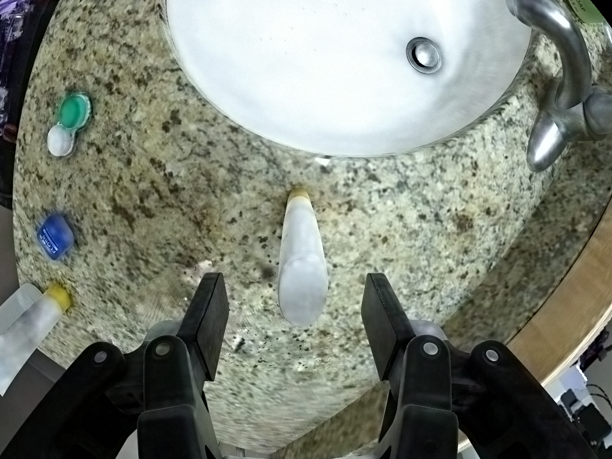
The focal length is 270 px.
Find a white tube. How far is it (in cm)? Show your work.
Pixel: (297, 234)
Edge pixels: (279, 261), (325, 261)
Apparent size = 325 - 279 = 46 px
Real size: about 2.0 cm
Distance from the camera = focal length * real size / apparent size = 270 * 2.0 / 46 = 11.7 cm
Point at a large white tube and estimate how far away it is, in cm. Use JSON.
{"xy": [27, 325], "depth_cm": 18.7}
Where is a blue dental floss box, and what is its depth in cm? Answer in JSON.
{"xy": [59, 234], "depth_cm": 20.5}
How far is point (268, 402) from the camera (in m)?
0.347
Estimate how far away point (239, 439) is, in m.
0.422
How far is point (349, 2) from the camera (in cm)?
22.9
